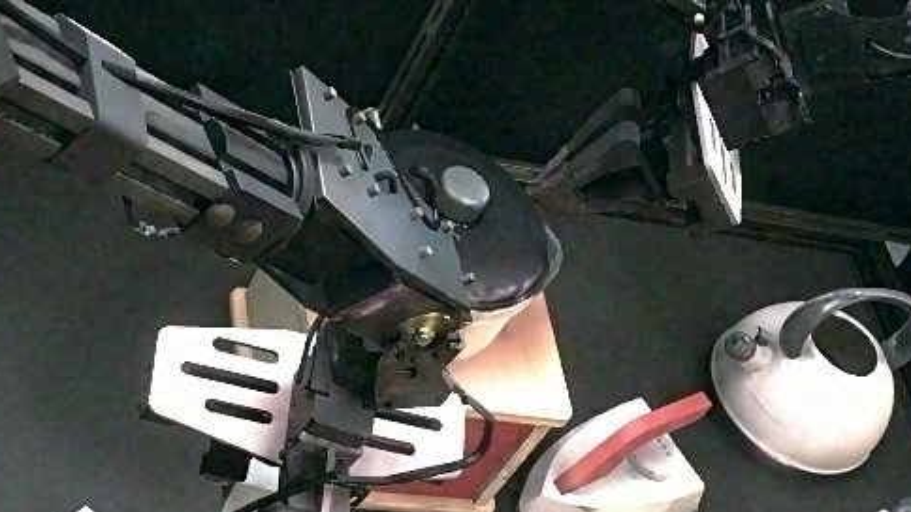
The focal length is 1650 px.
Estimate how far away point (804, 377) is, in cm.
107.8
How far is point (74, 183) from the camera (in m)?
0.99
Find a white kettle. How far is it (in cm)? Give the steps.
Position in the image: (806, 364)
Opposite edges: (761, 462), (847, 288)
Span in the image = √((847 - 761)² + (462 - 288)²) = 194 px
Actual span ≈ 13.3 cm
Depth = focal length × actual span / span in the image = 1650 × 13.3 / 194 = 113.1 cm
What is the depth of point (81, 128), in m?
0.47
